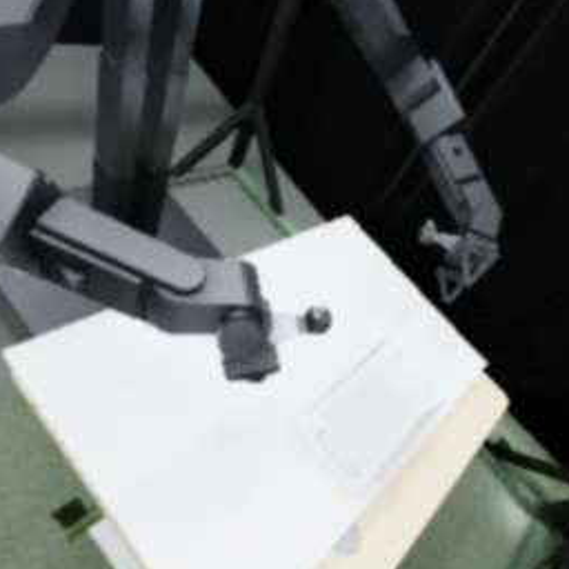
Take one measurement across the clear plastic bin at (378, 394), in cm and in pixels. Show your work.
Real span ≈ 18.0 cm
Edges: (340, 378), (408, 453)
Apparent span = √((408 − 340)² + (453 − 378)²) = 101 px
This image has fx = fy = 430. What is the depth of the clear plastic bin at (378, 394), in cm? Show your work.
Depth = focal length × real span ÷ apparent span = 430 × 18.0 ÷ 101 = 76.6 cm
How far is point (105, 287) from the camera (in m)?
0.399
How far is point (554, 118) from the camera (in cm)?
139.1
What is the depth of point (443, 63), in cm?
148.3
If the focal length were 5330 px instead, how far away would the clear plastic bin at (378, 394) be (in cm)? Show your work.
Depth = focal length × real span ÷ apparent span = 5330 × 18.0 ÷ 101 = 949.9 cm
